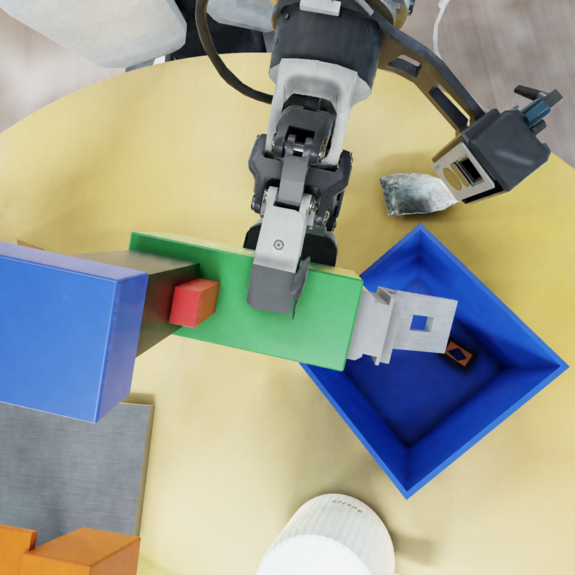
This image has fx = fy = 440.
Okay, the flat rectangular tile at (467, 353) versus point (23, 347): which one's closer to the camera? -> Point (23, 347).
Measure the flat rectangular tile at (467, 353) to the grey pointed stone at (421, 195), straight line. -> 0.135 m.
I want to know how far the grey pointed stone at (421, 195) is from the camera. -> 0.373 m.
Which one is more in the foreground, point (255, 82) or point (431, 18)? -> Point (255, 82).
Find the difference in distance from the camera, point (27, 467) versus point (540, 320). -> 0.078 m.
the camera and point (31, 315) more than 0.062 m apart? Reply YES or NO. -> YES.
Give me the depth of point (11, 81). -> 1.658 m.
